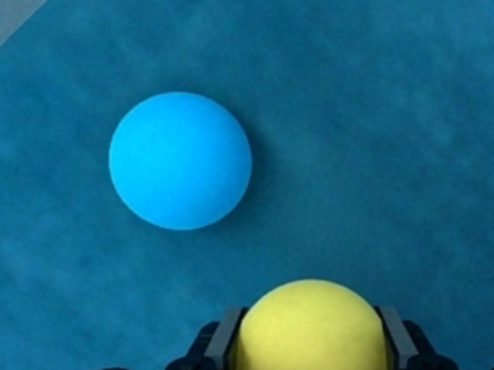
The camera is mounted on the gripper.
For the TCP to aim directly at the large blue ball located at <163, 138>, the required in-plane correction is 0.058 m left and 0.066 m up.
In the pointing direction, the distance still to close between the jaws and the large blue ball located at <163, 138> is 0.039 m.
